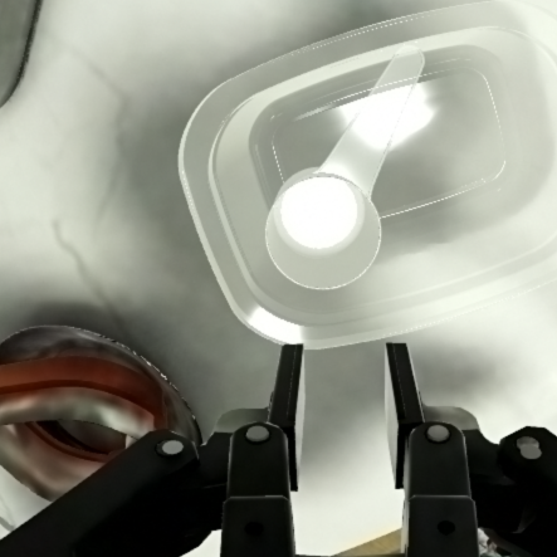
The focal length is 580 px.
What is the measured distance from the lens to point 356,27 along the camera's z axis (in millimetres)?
235

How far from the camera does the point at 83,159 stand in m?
0.273

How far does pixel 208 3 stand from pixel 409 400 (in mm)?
195

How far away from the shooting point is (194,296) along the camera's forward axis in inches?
11.68

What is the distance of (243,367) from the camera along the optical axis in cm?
31.2

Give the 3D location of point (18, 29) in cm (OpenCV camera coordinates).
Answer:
(-12.4, -10.9, 23.0)

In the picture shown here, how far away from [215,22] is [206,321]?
0.494 feet

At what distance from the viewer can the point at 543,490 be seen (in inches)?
3.93

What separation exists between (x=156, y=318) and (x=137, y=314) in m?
0.011

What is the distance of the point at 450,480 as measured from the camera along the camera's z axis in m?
0.103

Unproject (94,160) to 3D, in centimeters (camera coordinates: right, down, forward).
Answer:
(-9.2, -5.6, 27.2)

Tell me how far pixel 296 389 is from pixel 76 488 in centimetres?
5.8

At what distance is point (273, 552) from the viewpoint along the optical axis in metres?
0.086

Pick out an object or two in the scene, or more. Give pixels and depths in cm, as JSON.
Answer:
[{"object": "measuring spoon", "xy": [358, 156], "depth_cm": 23.0}]

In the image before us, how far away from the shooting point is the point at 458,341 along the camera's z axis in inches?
11.56
